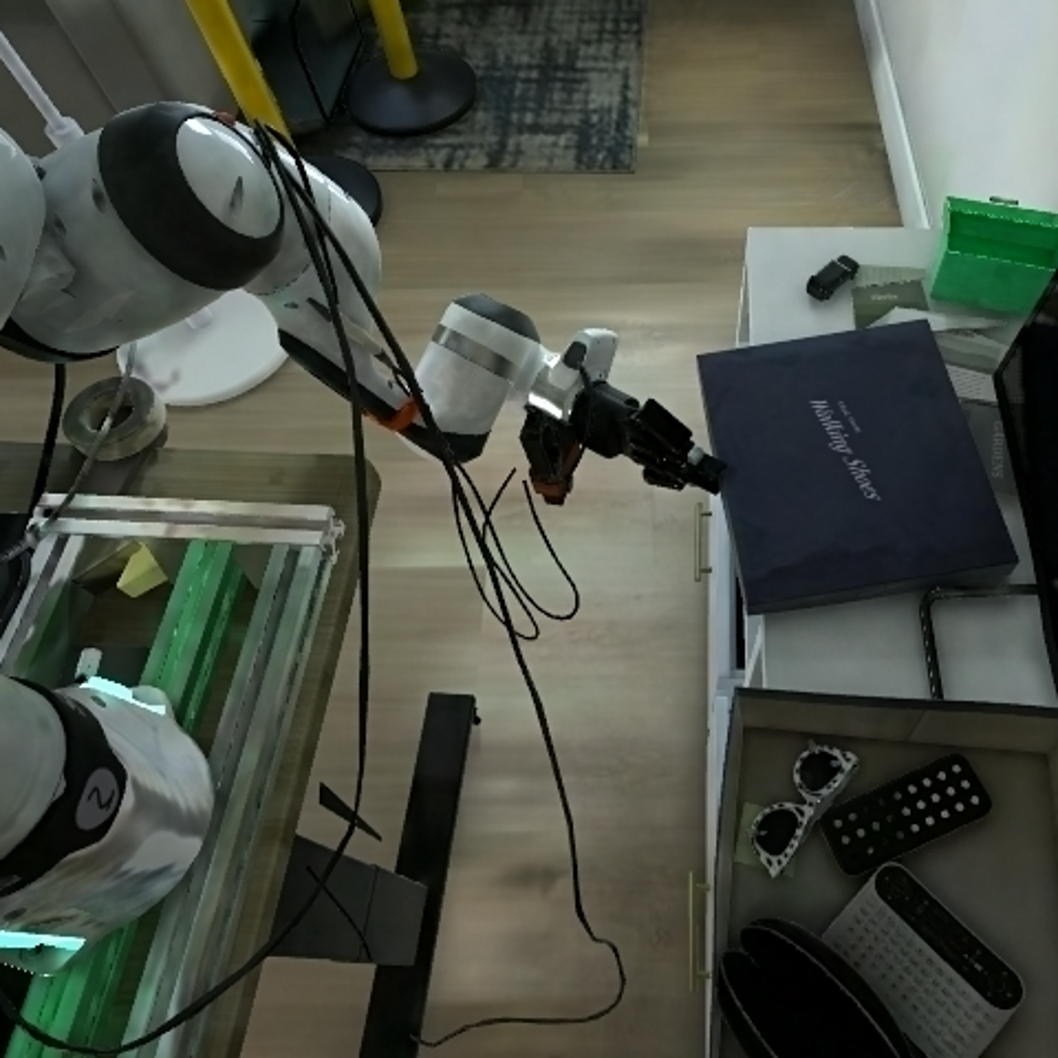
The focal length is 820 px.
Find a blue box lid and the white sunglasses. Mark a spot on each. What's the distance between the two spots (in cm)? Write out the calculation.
Blue box lid: at (904, 477), depth ≈ 83.8 cm
White sunglasses: at (827, 770), depth ≈ 70.9 cm
Difference across the image ≈ 28.4 cm
Depth difference = 83.8 − 70.9 = 12.9 cm
Straight-line distance = √(difference across the image² + depth difference²) = √(28.4² + 12.9²) = 31.2 cm
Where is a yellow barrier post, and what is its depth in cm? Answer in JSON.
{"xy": [386, 106], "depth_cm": 204.6}
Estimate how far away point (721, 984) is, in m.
0.615
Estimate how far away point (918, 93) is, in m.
1.803
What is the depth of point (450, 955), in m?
1.200
